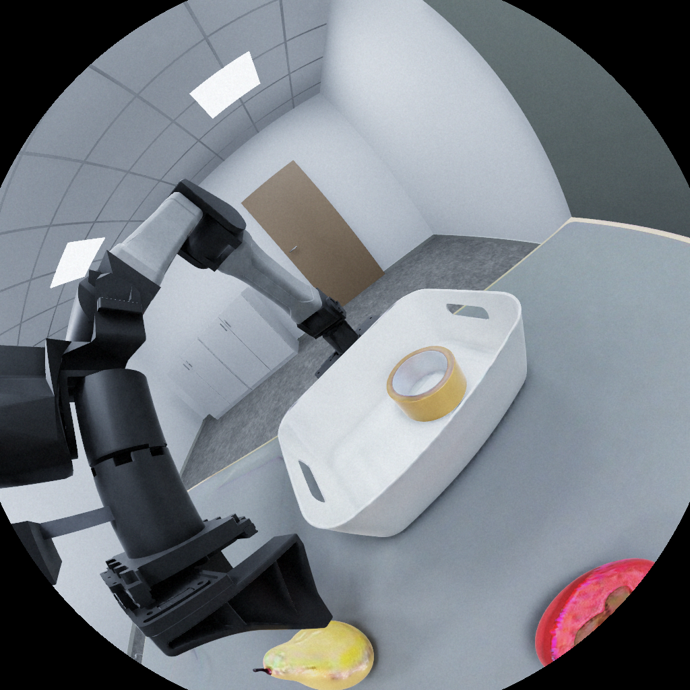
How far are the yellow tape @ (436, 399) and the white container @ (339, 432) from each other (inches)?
6.2 in.
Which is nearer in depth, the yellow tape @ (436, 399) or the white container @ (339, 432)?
The yellow tape.
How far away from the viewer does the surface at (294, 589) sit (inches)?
4.1 in.
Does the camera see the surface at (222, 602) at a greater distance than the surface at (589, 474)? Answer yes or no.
No.
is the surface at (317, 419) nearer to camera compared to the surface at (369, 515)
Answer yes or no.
No.
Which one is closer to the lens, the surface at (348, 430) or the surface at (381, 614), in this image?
The surface at (381, 614).
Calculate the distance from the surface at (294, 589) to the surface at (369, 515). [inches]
3.1 in.
